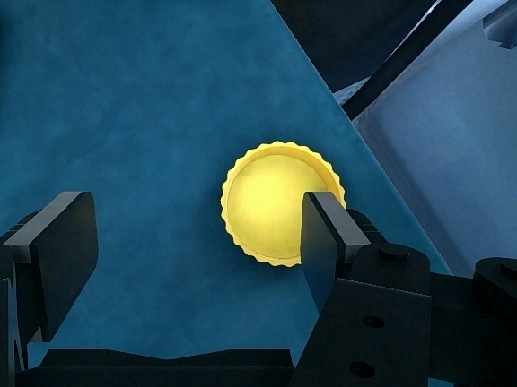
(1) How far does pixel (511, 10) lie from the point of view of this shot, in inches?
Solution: 13
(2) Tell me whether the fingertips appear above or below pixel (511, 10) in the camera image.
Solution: below
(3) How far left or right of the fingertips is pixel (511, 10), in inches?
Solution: right 8
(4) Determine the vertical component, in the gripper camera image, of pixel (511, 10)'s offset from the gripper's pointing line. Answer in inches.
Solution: up 3
